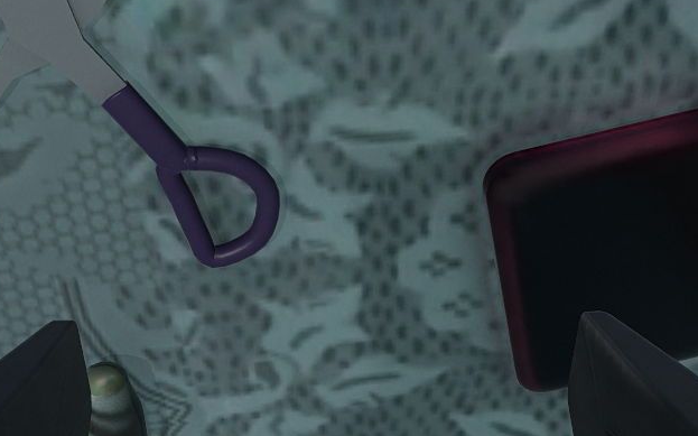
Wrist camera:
Input: How much is the distance from the point at (112,127) to the purple handled scissors at pixel (48,14)? Tell me briefly.
Output: Looks like 31 millimeters.
Input: I need to know: is the point at (128,326) nearer the camera than the point at (112,127) is? Yes or no?
Output: No.
Input: Please report the distance between the lens and the purple handled scissors at pixel (48,14). Tell me briefly.
Output: 193 millimeters or so.
Input: What is the distance between the camera and the point at (416,197)? Tell me briefly.
Output: I'd say 238 millimeters.
Input: What distance separates the point at (416,197) from the point at (128,326)? Tell me briefly.
Output: Looks like 83 millimeters.
Input: how far away is the point at (65,185) from the camera in this shot
Tell me briefly.
Output: The depth is 224 millimeters.
Input: Report the depth value at the point at (394,356). Tell me briefly.
Output: Somewhere near 272 millimeters.
Input: Estimate depth: the point at (392,296). Tell me briefly.
Output: It's 258 millimeters away.
